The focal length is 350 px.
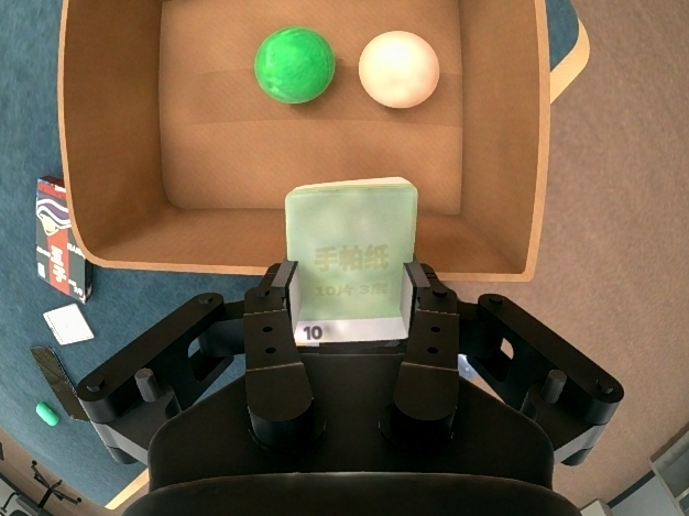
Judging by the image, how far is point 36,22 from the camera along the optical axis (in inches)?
9.04

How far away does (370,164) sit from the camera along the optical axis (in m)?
0.300

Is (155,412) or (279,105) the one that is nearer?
(155,412)

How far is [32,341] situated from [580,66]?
853 mm

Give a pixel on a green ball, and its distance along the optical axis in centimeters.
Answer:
[279,59], 21.2 centimeters

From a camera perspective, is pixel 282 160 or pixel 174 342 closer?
pixel 174 342

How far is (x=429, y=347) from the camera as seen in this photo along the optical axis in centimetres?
7.6

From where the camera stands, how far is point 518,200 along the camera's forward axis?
0.194m

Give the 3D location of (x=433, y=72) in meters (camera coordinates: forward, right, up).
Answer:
(0.220, 0.064, 0.135)

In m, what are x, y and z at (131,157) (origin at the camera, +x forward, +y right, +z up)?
(0.245, -0.179, 0.084)

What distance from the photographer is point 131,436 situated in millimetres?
61

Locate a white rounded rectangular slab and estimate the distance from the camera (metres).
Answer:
(73, 329), 0.382 metres

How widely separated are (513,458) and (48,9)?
53.7cm

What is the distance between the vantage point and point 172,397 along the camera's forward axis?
74 mm

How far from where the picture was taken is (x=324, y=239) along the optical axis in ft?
0.451

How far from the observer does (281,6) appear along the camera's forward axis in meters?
0.246

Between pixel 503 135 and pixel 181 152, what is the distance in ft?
0.914

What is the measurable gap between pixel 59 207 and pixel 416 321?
1.347 feet

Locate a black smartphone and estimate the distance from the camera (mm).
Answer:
(54, 380), 420 mm

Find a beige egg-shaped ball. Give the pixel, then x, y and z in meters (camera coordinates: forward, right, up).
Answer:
(391, 62), at (0.212, 0.033, 0.136)

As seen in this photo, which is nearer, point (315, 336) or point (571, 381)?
point (571, 381)
